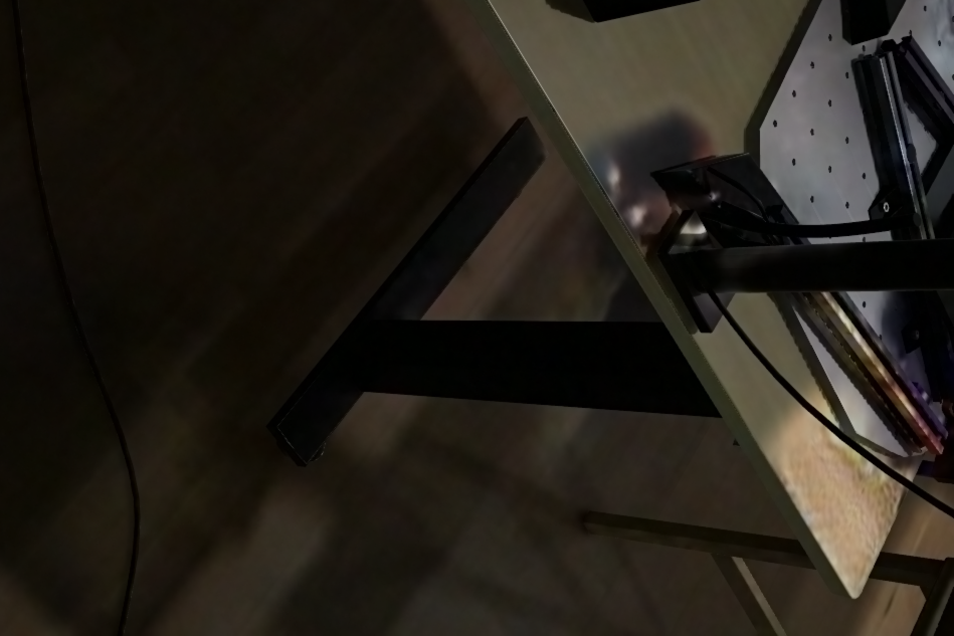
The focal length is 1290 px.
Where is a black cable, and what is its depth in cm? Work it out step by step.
Location: (819, 233)
Opposite edges: (726, 224), (919, 225)
Apparent size = √((919 − 726)² + (225 − 224)²) = 193 px
Real size ≈ 14.2 cm
Depth = focal length × real size ÷ apparent size = 1290 × 14.2 ÷ 193 = 94.9 cm
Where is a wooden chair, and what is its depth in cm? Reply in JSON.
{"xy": [728, 552], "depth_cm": 198.8}
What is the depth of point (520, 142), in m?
1.994
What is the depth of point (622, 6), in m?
0.901
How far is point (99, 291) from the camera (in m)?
1.637
